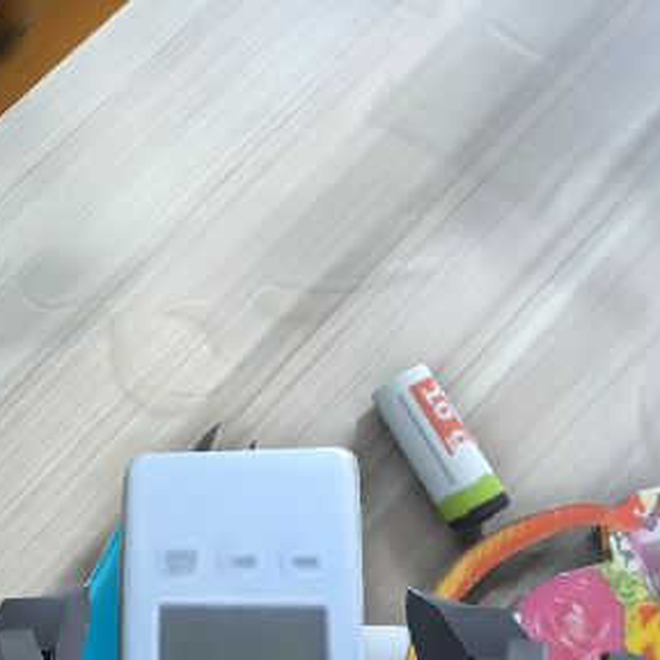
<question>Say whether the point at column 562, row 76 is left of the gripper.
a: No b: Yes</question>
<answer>a: No</answer>
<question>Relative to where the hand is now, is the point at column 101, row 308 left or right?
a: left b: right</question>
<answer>a: left</answer>
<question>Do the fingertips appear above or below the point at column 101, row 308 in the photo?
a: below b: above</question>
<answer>a: below</answer>
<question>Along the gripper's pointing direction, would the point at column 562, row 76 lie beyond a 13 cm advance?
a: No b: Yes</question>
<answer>a: No</answer>
